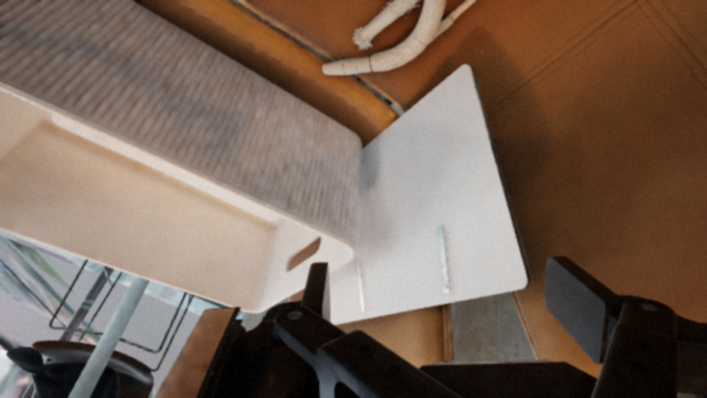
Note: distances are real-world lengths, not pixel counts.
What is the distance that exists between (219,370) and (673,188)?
0.990 feet

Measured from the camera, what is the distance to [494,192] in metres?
0.30

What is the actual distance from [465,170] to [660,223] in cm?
13.7

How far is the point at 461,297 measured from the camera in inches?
12.81

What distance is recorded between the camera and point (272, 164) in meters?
0.36

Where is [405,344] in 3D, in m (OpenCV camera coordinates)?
(0.052, 0.143, 0.379)

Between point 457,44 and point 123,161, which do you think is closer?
point 457,44

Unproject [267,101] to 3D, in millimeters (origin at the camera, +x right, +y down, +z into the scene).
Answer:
(-89, -102, 400)

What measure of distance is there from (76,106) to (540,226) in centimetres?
37.3

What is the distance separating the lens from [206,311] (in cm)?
10.3

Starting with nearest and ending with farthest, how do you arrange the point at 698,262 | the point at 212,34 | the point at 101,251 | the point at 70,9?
the point at 698,262 < the point at 70,9 < the point at 212,34 < the point at 101,251

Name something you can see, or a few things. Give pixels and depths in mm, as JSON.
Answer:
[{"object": "white rope", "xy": [369, 30], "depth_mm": 360}]

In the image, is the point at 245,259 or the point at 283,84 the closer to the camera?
the point at 283,84

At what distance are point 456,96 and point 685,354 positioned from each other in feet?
0.92

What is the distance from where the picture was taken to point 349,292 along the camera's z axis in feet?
1.55

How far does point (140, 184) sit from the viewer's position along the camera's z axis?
0.56m

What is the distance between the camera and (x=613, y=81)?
1.025ft

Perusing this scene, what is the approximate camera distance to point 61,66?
29.3cm
